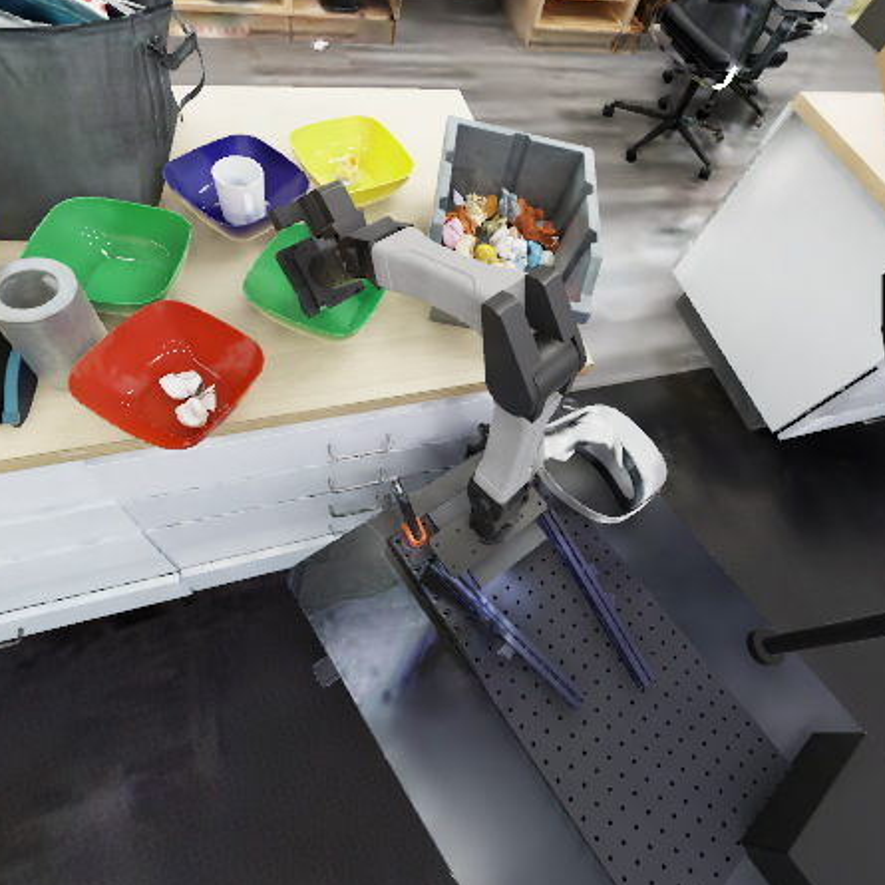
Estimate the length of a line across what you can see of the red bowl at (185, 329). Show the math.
Real size ≈ 19.6 cm
Edge pixels: (125, 433), (205, 312)
Size in pixels = √((205 − 125)² + (433 − 312)²) = 145 px
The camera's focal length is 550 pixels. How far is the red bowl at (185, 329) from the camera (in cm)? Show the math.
Distance = focal length × real size / size in pixels = 550 × 19.6 / 145 = 74.3 cm
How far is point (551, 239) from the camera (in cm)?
102.6
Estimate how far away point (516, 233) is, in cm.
104.1
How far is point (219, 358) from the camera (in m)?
0.80
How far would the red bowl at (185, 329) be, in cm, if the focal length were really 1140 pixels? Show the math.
Distance = focal length × real size / size in pixels = 1140 × 19.6 / 145 = 154.1 cm
